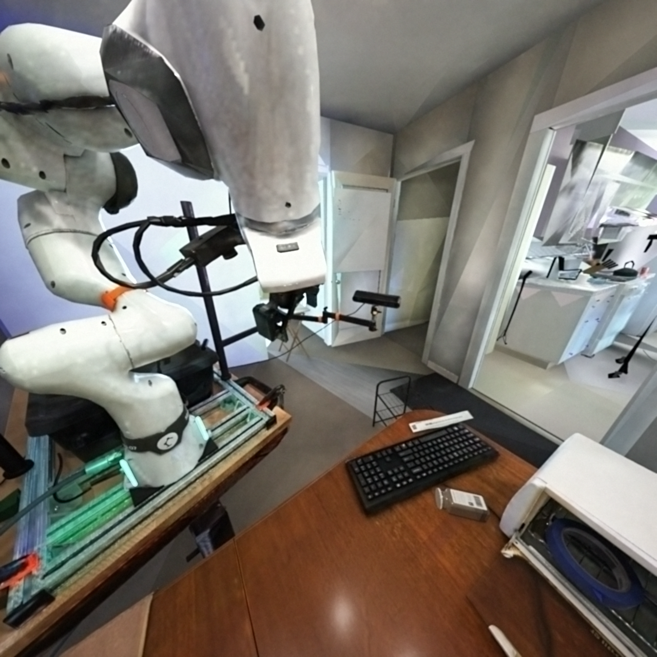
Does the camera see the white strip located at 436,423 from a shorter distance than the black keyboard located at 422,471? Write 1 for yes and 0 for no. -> 0
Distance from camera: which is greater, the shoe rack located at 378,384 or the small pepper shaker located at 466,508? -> the shoe rack
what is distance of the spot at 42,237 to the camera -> roughly 0.339 meters
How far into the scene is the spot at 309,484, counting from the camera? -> roughly 0.576 meters
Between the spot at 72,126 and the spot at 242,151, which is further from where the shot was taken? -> the spot at 72,126
